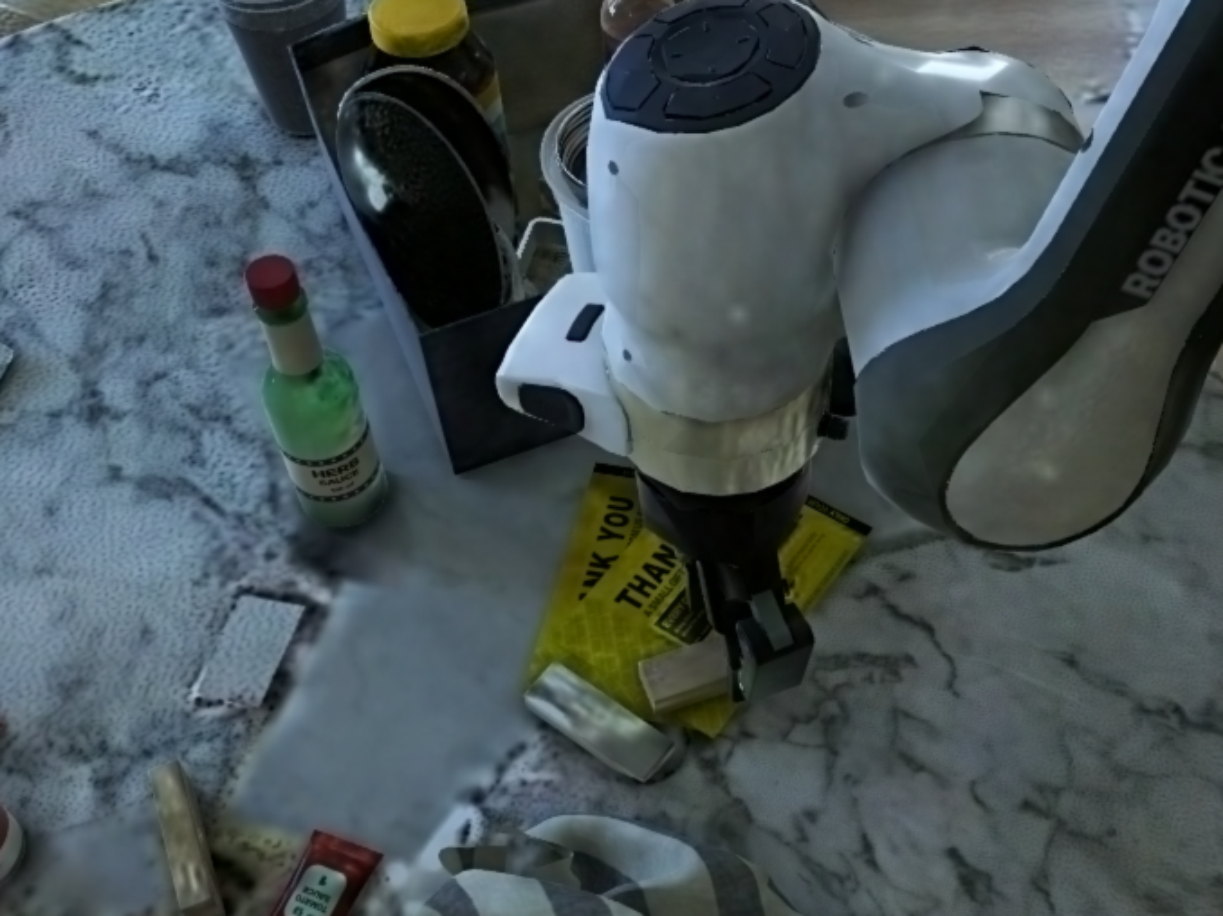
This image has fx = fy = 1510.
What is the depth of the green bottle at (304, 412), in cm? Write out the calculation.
True size ≈ 4.7 cm
Edges: (270, 423), (360, 396)
Size in pixels = √((360 − 270)² + (423 − 396)²) = 94 px
Distance from the camera = focal length × true size / size in pixels = 1510 × 4.7 / 94 = 75.5 cm
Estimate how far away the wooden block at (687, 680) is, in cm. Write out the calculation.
True size ≈ 2.8 cm
Edges: (677, 649), (695, 702)
Size in pixels = √((695 − 677)² + (702 − 649)²) = 56 px
Distance from the camera = focal length × true size / size in pixels = 1510 × 2.8 / 56 = 75.5 cm
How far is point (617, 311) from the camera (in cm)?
53.1
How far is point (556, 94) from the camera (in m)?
1.03
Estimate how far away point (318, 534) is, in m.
0.83
